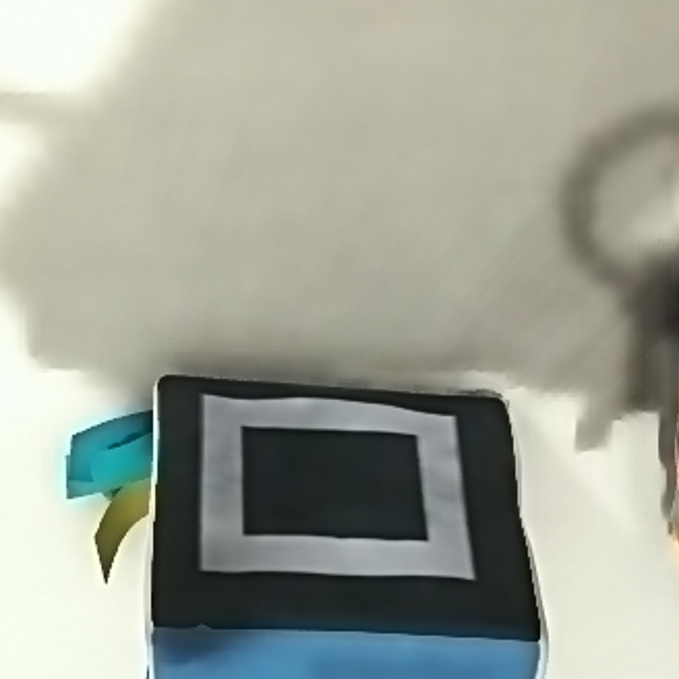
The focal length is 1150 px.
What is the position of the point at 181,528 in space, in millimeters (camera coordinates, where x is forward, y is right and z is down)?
(217, -31, 37)

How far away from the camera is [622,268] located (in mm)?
253

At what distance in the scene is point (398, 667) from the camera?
0.203 meters

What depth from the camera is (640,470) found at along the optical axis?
282 millimetres

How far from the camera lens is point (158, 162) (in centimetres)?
23.8

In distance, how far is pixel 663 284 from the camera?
255 millimetres

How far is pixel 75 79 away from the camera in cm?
22.9

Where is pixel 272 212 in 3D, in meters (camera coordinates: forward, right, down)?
(0.244, -0.014, -0.026)

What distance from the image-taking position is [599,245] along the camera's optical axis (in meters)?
0.250

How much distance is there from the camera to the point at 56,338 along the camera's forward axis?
26.0 centimetres

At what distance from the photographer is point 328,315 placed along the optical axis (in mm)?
258
